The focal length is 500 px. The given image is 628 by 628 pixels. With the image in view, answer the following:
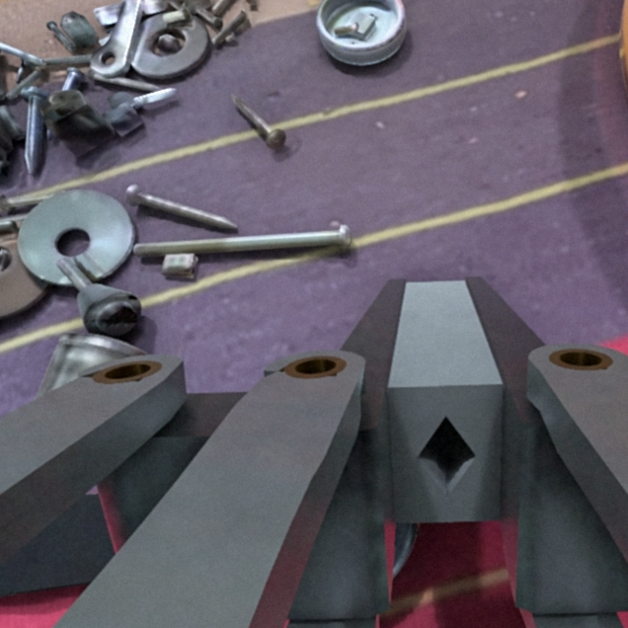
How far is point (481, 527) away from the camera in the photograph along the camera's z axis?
103 mm

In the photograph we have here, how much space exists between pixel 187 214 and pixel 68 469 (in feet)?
0.386

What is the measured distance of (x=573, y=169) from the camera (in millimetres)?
130

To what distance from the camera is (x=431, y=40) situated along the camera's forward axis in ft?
0.520

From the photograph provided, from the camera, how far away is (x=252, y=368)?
0.132m

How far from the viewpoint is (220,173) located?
157 millimetres

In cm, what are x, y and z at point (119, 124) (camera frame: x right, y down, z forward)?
(-5.1, -5.3, 16.6)

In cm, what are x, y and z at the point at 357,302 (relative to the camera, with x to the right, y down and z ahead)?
(1.3, -0.2, 13.1)

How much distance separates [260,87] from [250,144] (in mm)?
21

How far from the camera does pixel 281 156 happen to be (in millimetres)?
155

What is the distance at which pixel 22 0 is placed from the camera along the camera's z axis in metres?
0.204

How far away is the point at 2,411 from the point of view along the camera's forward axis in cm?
14.4

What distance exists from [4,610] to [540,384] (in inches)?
5.24
